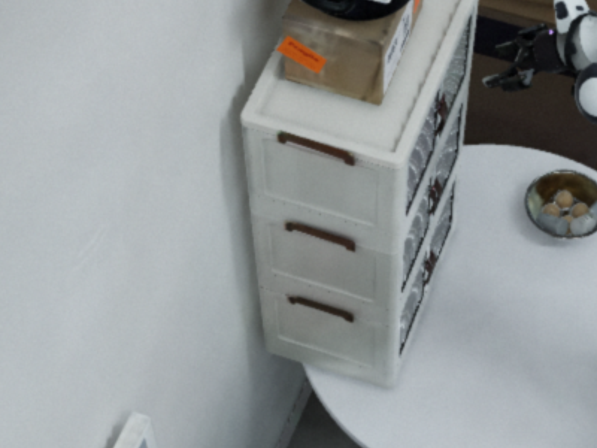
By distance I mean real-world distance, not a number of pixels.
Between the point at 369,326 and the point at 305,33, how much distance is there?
2.403ft

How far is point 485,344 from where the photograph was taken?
3.12 meters

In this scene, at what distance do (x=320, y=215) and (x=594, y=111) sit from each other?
588mm

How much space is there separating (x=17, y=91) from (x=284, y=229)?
1.00 meters

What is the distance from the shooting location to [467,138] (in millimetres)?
4194

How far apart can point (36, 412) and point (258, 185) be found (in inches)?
27.07

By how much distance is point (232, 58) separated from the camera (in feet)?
8.12

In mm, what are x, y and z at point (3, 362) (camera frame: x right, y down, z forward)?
(-400, 188, 1947)

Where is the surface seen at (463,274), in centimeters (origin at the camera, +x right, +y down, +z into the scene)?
(37.8, 11.5, 323.1)

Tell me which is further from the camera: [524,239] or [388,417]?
[524,239]

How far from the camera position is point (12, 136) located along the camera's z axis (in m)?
1.78

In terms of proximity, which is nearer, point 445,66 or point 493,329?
point 445,66

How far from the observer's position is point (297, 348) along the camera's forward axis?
3.07 meters

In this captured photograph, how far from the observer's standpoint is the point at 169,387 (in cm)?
268.7

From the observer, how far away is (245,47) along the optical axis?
8.283 ft

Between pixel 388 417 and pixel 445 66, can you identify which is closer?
pixel 445 66

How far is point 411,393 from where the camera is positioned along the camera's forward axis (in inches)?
120.62
